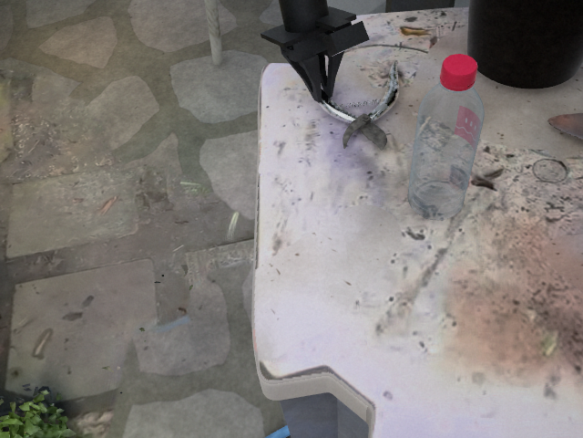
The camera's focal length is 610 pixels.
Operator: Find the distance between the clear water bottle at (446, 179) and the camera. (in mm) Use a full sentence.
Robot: The distance from the camera to the clear water bottle at (446, 179) is 625 millimetres.
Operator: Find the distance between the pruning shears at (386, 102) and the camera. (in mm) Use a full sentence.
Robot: The distance from the camera to the pruning shears at (386, 102) is 791 millimetres.
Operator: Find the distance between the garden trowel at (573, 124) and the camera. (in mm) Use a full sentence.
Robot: The distance from the camera to the garden trowel at (573, 124) is 761 millimetres.
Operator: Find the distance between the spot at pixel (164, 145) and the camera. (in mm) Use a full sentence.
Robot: The distance from the camera to the spot at pixel (164, 145) is 1760 millimetres.
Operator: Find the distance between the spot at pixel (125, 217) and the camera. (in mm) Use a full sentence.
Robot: The distance from the camera to the spot at pixel (125, 217) is 1606 millimetres.
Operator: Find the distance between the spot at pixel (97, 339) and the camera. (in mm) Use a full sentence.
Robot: The distance from the camera to the spot at pixel (97, 339) is 1393 millimetres.
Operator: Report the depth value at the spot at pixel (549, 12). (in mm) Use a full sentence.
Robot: Judging by eye, the spot at pixel (549, 12) is 695 millimetres from the camera.
